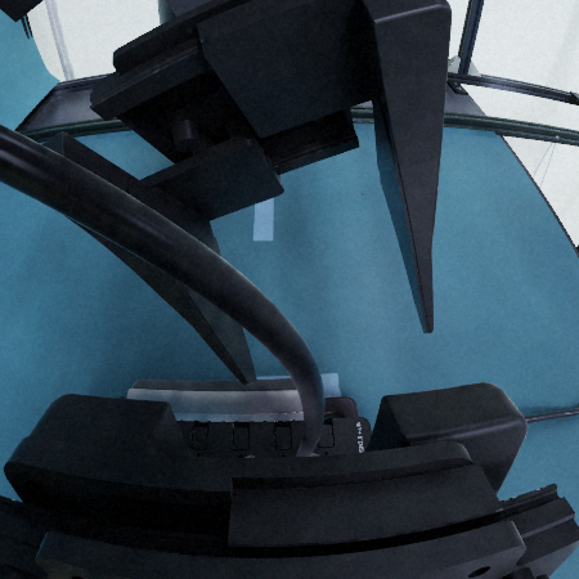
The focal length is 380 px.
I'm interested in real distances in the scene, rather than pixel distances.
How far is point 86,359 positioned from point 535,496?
290 mm

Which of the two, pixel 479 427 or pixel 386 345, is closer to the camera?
pixel 479 427

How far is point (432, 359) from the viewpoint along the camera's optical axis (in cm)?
26.6

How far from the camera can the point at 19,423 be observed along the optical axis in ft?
0.736

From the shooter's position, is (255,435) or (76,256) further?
(76,256)

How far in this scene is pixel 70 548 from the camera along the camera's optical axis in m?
0.027

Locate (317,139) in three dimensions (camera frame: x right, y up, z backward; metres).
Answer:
(0.012, 0.064, -0.155)

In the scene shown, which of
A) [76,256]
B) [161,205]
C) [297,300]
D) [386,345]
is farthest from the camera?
[76,256]

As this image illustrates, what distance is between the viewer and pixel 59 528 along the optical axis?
1.41 inches

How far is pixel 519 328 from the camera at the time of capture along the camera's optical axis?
0.278m

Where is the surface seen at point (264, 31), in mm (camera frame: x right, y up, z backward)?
(-6, 61, -76)

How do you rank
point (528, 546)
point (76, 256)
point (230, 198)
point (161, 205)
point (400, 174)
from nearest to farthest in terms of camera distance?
point (528, 546) → point (400, 174) → point (161, 205) → point (230, 198) → point (76, 256)

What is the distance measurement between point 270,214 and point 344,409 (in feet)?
0.638

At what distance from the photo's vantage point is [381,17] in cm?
6.6

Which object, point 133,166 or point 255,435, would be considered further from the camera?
point 133,166

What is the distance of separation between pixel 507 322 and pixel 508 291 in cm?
3.4

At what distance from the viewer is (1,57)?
15.13 inches

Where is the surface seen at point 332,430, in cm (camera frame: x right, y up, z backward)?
(2.2, -7.1, -18.3)

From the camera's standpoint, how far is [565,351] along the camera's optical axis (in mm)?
263

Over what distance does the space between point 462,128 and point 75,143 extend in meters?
0.501

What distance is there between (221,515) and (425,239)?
0.103 metres

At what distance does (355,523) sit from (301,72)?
0.104m

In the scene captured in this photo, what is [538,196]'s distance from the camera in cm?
37.9
